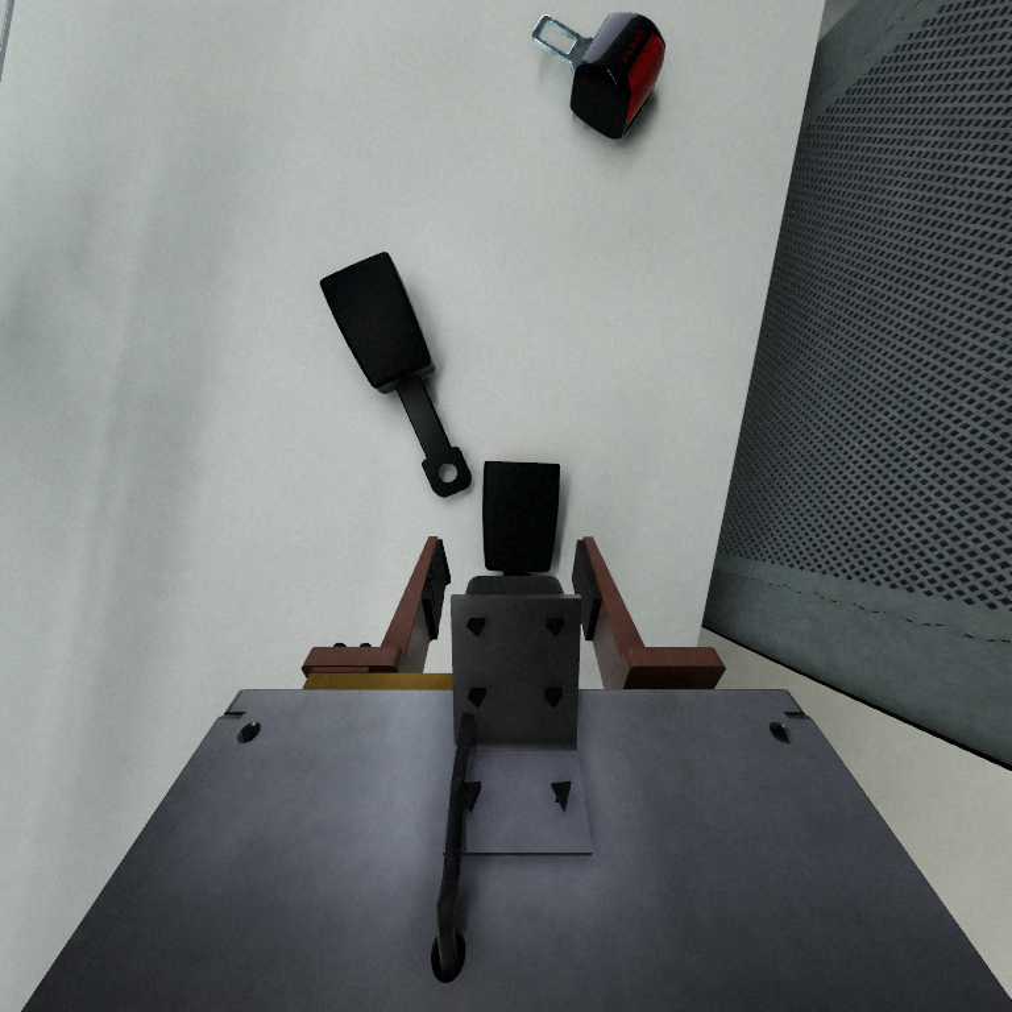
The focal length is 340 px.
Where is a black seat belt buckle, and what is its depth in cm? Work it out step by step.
Location: (519, 538)
Edges: (482, 518), (557, 518)
Span in pixels = 557 - 482 = 75 px
Actual span ≈ 4.8 cm
Depth = focal length · actual span / span in pixels = 340 · 4.8 / 75 = 21.8 cm
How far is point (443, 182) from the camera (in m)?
0.247
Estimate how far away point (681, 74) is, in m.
0.245
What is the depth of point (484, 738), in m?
0.075
